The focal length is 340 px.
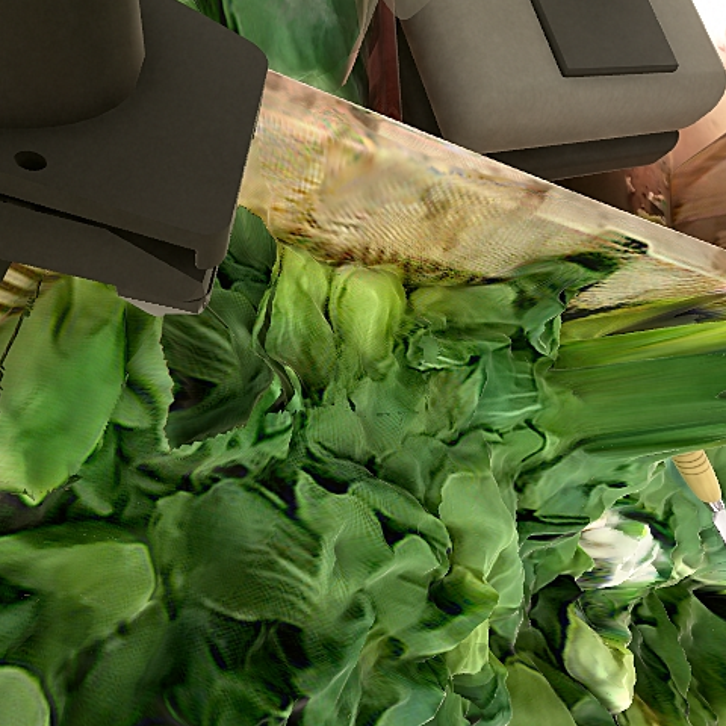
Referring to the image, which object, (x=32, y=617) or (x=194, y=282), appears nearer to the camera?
(x=194, y=282)

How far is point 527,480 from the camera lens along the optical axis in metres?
0.266

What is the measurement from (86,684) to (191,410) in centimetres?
15.4

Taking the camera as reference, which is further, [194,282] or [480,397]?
[480,397]

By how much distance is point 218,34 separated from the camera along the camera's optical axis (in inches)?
3.43

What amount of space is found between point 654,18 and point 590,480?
0.623 m

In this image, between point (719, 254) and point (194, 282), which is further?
point (719, 254)

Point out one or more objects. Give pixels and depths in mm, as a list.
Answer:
- knife (694,472): 265 mm
- bok choy (43,406): 166 mm
- cream bin (321,168): 186 mm

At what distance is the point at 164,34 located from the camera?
0.262 feet

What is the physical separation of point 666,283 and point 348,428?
0.239 metres

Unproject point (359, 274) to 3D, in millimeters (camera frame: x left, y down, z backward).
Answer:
(1, -71, -268)

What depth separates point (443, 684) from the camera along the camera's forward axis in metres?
0.193

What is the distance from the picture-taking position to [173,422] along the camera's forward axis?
0.202 metres

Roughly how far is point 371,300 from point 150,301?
0.564ft

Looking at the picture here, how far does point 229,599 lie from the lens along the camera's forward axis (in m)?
0.213

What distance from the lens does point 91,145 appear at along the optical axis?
0.065m

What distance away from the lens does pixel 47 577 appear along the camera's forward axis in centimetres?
19.7

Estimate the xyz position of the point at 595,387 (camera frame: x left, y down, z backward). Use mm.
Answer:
(-176, 18, -244)
